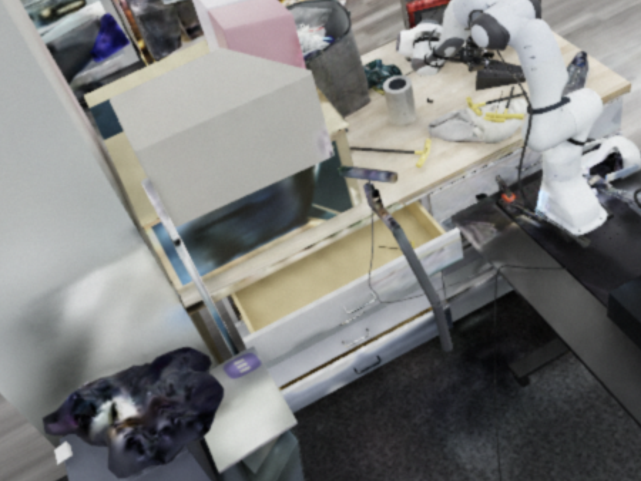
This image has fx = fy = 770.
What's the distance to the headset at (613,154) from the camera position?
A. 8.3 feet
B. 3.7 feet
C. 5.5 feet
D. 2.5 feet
A
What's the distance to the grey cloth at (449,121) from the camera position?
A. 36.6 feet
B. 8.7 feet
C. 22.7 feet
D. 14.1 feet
B
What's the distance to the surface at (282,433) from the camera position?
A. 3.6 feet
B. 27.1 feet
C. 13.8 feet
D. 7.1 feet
D
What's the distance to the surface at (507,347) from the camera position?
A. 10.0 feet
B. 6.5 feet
A
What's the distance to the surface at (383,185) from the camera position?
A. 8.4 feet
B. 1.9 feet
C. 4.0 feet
A
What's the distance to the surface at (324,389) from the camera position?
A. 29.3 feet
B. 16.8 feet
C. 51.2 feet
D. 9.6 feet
D
